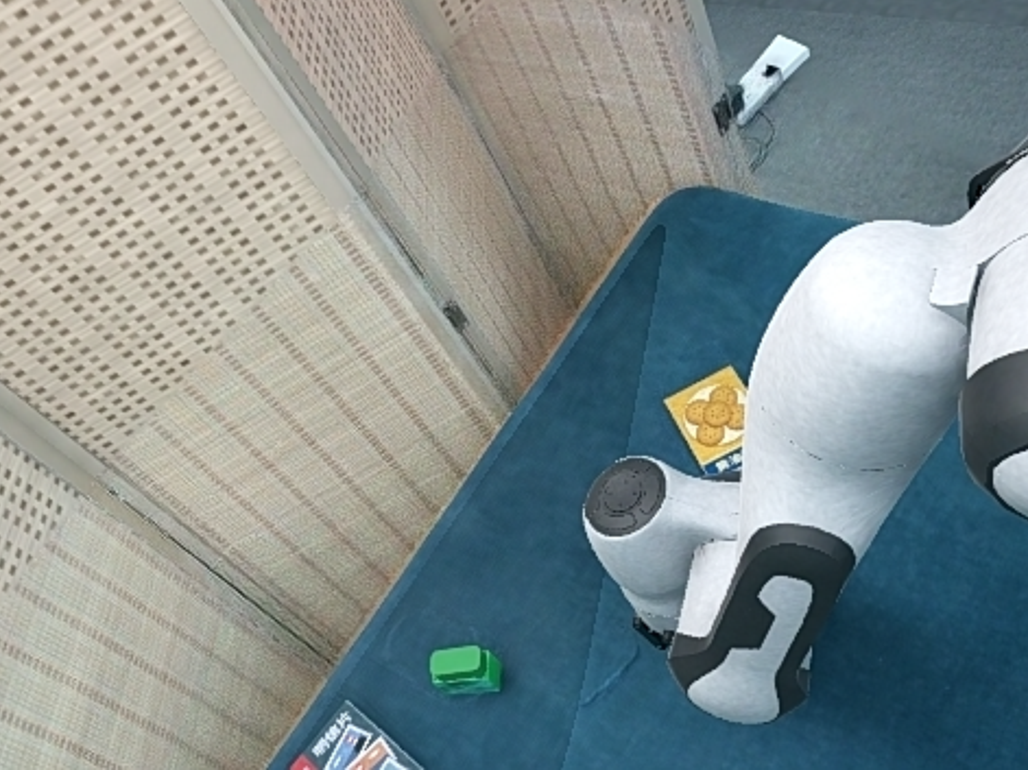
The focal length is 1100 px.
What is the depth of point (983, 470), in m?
0.466
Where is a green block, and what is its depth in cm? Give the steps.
Pixel: (450, 677)
Edges: (432, 672), (501, 667)
Span in the image = √((501 - 432)² + (672 - 667)²) = 69 px
Real span ≈ 7.7 cm
Distance = focal length × real span / span in the image = 1100 × 7.7 / 69 = 122.8 cm
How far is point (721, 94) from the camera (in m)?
2.085
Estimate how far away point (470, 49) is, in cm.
170.0
